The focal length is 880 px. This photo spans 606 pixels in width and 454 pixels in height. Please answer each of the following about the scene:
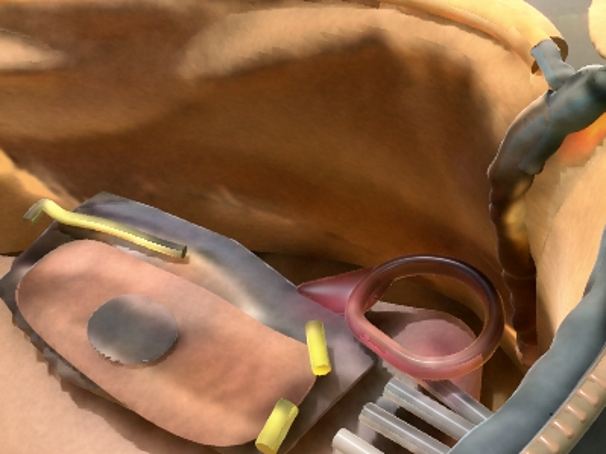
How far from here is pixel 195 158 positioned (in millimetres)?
310

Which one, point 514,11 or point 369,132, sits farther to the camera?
point 369,132

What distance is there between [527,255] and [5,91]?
0.561 ft

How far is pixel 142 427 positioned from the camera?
26.3 cm

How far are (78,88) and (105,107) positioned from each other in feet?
0.04

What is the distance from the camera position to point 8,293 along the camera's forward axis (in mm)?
278

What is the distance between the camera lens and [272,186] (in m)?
0.31

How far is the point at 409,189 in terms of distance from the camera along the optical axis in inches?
10.51

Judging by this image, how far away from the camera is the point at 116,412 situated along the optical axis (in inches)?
10.44

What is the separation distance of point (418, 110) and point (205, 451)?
11.4 cm

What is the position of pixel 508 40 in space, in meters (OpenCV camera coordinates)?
(0.046, -0.042, 0.195)

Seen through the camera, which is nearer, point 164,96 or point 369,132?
point 369,132

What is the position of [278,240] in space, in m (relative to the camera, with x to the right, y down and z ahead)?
(-0.009, 0.005, 0.337)

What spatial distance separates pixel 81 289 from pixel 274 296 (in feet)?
0.19

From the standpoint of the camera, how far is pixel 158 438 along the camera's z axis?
26.0 centimetres

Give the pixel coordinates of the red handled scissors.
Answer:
(351, 298)

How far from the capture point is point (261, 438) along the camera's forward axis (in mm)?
227

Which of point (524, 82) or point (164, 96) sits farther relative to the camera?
point (164, 96)
